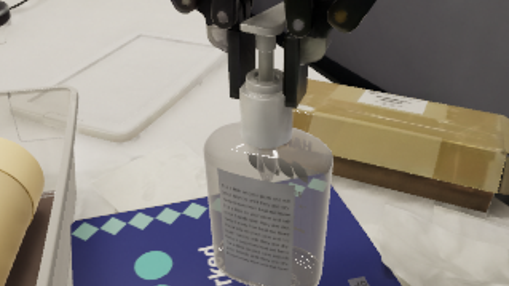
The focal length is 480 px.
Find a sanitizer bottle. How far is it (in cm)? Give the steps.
Pixel: (257, 214)
Edges: (204, 157), (325, 145)
Size in pixels = √((325 − 204)² + (157 − 145)²) = 122 px
True size ≈ 6.6 cm
Depth = focal length × true size / size in pixels = 480 × 6.6 / 122 = 26.0 cm
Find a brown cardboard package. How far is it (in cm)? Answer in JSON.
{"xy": [430, 162], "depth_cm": 49.6}
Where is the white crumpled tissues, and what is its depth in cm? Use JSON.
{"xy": [463, 267], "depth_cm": 43.0}
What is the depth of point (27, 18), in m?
1.005
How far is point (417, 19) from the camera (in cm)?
184.7
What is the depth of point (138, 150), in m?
0.599
